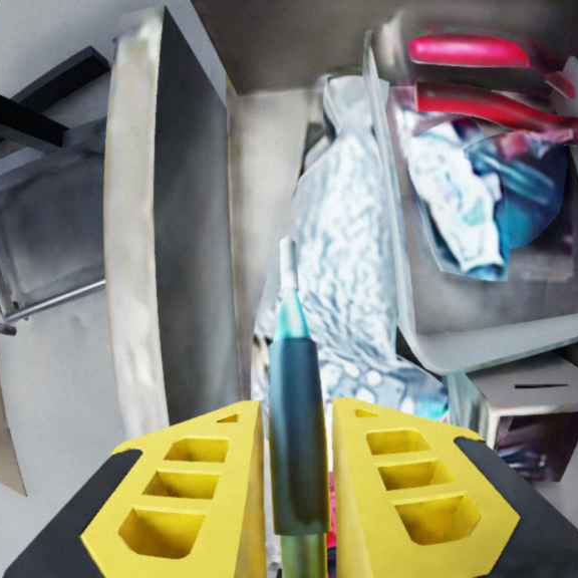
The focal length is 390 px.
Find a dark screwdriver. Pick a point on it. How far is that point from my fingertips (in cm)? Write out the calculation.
Where the fingertips would meet: at (297, 411), depth ≈ 9.2 cm
Dark screwdriver: at (307, 440), depth ≈ 8.1 cm
Forward = object depth − fingertip depth = 8.1 − 9.2 = -1.1 cm
Right of the fingertips ≈ 0.2 cm
Down from the fingertips ≈ 0.3 cm
Total distance = √(forward² + right² + down²) = √((-1.1)² + 0.2² + 0.3²) = 1.2 cm
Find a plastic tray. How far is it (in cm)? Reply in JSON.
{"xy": [461, 349], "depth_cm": 18.8}
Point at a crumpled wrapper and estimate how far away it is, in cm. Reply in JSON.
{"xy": [440, 188], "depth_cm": 19.4}
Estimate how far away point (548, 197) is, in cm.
18.9
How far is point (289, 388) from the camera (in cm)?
8.7
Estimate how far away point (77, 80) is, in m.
0.58
